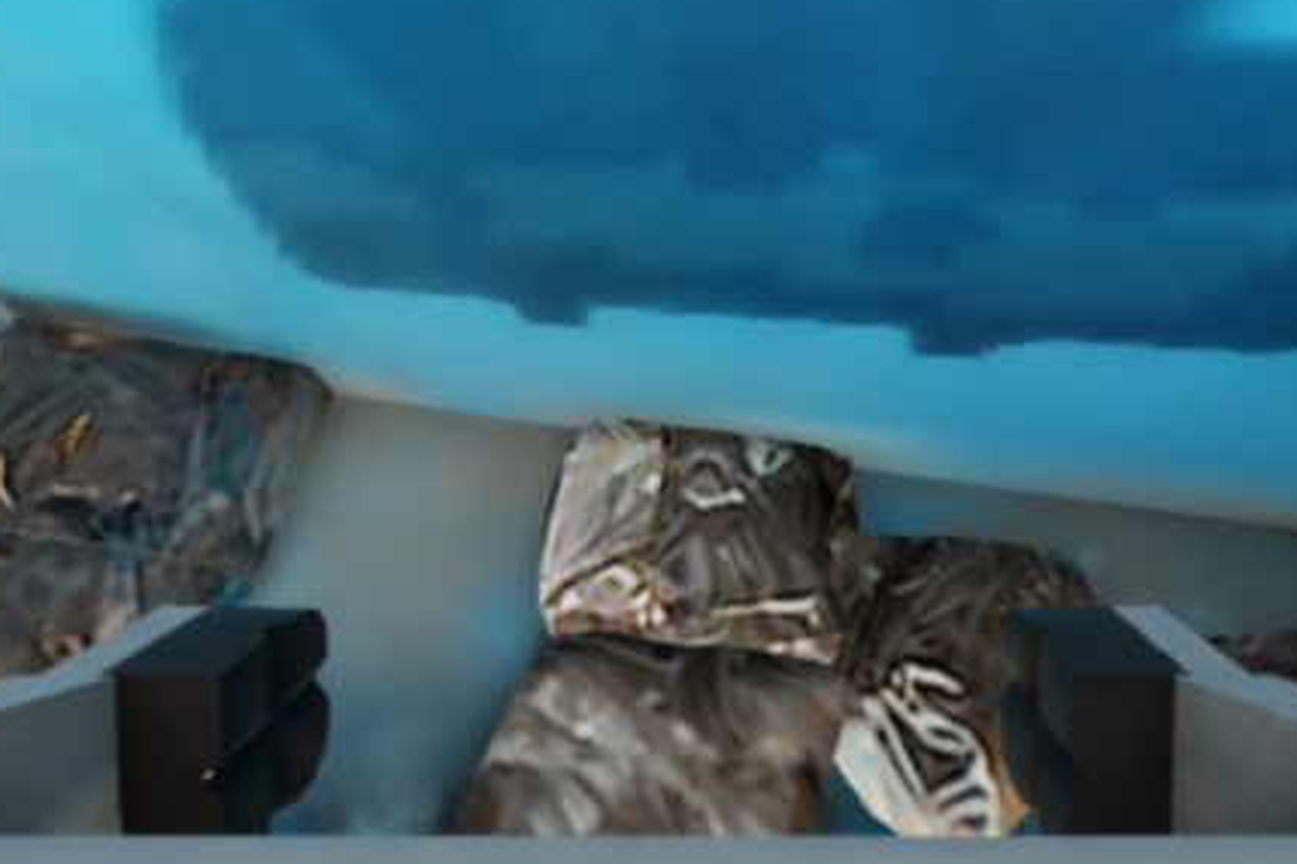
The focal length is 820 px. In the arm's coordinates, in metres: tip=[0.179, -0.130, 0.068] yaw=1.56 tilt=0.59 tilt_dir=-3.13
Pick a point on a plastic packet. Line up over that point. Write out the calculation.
Plastic packet: at (750, 577)
Where the gripper would land: (709, 746)
Error right in the picture: about 0.009 m
Error up in the picture: about 0.036 m
Picture right, in the arm's axes = (cos(yaw), sin(yaw)) = (cos(1.56), sin(1.56)) = (0.011, 1.000)
Picture up, in the arm's axes = (-sin(yaw), cos(yaw)) = (-1.000, 0.011)
Move = error right * picture right + error up * picture up = 0.009 * (0.011, 1.000) + 0.036 * (-1.000, 0.011) = (-0.036, 0.009) m
New position = tip + move = (0.179, -0.130) + (-0.036, 0.009) = (0.143, -0.121) m
Length of the move = sqrt((-0.036)^2 + 0.009^2) = 0.037 m
Lined up to begin with (within 0.02 m)? 0.037 >= 0.02, so no
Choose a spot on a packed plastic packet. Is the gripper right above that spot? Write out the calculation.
Packed plastic packet: at (53, 459)
Where the gripper would land: (709, 746)
Error right in the picture: about -0.168 m
Error up in the picture: about 0.065 m
Picture right, in the arm's axes = (cos(yaw), sin(yaw)) = (cos(1.56), sin(1.56)) = (0.011, 1.000)
Picture up, in the arm's axes = (-sin(yaw), cos(yaw)) = (-1.000, 0.011)
Move = error right * picture right + error up * picture up = -0.168 * (0.011, 1.000) + 0.065 * (-1.000, 0.011) = (-0.067, -0.167) m
New position = tip + move = (0.179, -0.130) + (-0.067, -0.167) = (0.112, -0.297) m
Length of the move = sqrt((-0.067)^2 + (-0.167)^2) = 0.180 m
Lined up (within 0.02 m)? 0.180 >= 0.02, so no
